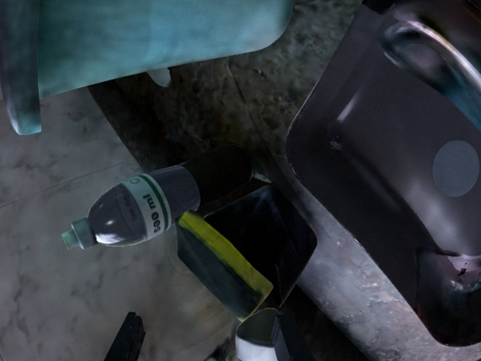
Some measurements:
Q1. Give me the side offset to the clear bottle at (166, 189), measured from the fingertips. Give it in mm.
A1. 42 left

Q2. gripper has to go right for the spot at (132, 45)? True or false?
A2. false

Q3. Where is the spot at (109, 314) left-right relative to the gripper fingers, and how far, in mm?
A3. 120 left

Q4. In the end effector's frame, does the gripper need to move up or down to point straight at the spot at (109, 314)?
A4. down

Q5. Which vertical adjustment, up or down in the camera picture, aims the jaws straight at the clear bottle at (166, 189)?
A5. up

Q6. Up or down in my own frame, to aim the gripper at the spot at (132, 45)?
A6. up

